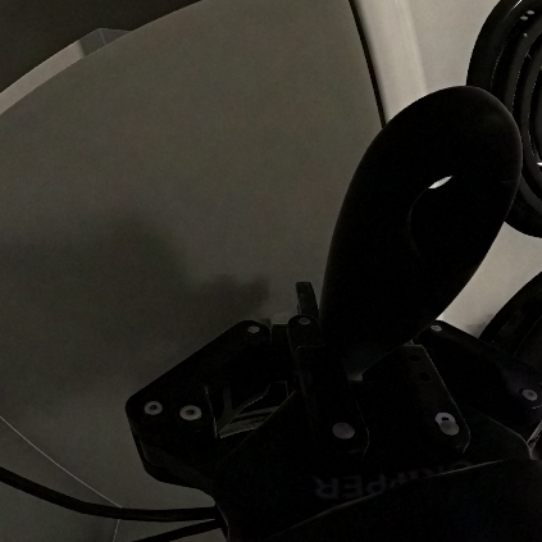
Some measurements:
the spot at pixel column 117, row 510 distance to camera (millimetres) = 96
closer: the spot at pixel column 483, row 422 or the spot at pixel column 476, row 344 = spot at pixel column 483, row 422
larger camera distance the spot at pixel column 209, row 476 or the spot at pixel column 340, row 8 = spot at pixel column 340, row 8
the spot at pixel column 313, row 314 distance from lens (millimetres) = 135
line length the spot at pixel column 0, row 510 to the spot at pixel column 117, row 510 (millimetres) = 477
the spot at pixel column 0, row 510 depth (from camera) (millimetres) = 315
